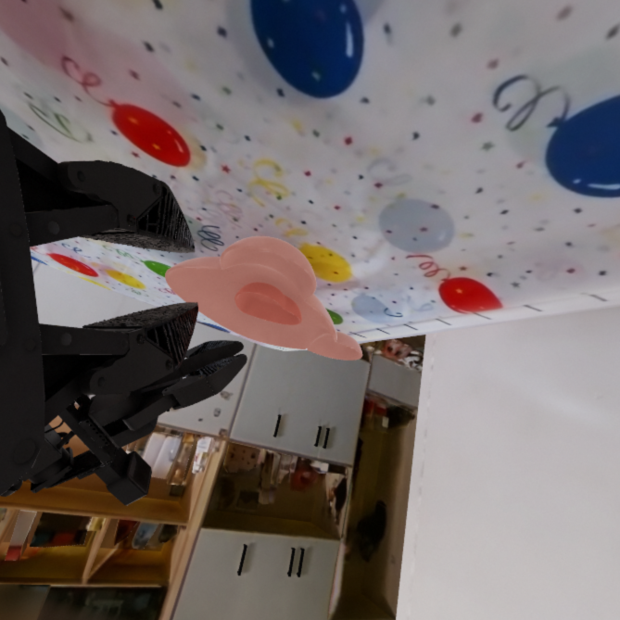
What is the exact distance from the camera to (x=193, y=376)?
0.364 m

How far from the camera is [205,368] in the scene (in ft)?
1.229

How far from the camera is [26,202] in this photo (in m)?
0.089

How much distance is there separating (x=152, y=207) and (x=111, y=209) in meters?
0.026

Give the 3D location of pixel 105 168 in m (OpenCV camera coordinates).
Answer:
(-0.070, -0.048, 0.107)

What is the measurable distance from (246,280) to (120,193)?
0.645 ft

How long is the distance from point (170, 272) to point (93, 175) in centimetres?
17.6

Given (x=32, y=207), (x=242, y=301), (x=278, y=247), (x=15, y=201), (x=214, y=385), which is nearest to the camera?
(x=15, y=201)

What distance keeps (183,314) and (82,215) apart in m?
0.074

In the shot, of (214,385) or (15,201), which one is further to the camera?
(214,385)

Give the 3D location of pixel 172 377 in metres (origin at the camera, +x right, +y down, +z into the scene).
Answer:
(-0.179, 0.086, 0.405)

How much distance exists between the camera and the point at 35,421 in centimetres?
6.8

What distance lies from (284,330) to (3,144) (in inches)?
13.43

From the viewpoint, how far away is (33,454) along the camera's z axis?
0.068m

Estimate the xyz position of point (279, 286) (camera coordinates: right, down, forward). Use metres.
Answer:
(-0.033, -0.022, 0.307)

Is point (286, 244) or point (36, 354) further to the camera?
point (286, 244)

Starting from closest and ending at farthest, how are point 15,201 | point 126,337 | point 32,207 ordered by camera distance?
point 15,201 → point 32,207 → point 126,337

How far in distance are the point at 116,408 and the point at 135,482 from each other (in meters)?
0.132

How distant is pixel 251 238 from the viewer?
20.3 cm

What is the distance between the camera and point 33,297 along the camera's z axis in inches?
2.66

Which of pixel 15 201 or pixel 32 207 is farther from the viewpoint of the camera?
pixel 32 207

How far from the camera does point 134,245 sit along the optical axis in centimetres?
15.5

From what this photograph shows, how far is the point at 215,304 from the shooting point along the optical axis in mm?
355
